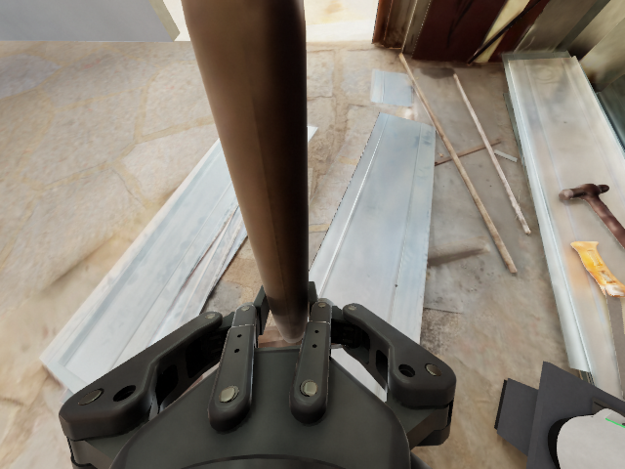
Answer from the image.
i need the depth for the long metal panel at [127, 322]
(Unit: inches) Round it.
~25 inches.
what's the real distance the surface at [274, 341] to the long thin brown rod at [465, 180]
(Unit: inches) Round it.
~35 inches.
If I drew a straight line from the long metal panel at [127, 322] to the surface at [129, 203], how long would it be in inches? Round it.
~21 inches.
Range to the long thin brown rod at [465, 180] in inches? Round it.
~28 inches.
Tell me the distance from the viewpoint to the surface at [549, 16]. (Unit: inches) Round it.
~32 inches.
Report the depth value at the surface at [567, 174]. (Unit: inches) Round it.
~24 inches.
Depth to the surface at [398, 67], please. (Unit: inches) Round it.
~40 inches.
